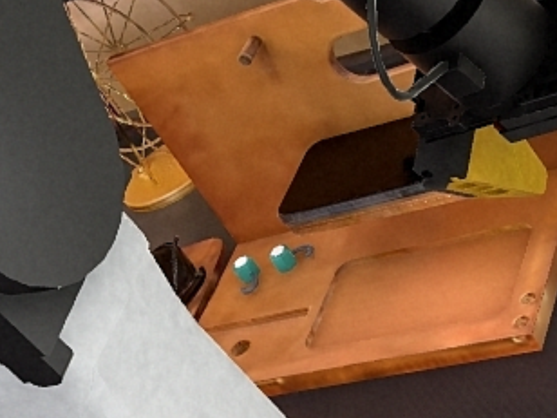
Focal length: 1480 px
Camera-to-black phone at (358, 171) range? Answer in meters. 0.925 m.
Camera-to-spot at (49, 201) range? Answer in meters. 0.359 m.
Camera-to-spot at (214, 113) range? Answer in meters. 1.001 m.
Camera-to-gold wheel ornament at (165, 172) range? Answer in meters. 1.252 m.
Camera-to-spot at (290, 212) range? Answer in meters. 0.930 m.
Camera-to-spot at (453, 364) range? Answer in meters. 0.861 m.
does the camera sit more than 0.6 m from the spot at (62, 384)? No.
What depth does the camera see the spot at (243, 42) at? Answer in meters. 0.952 m.
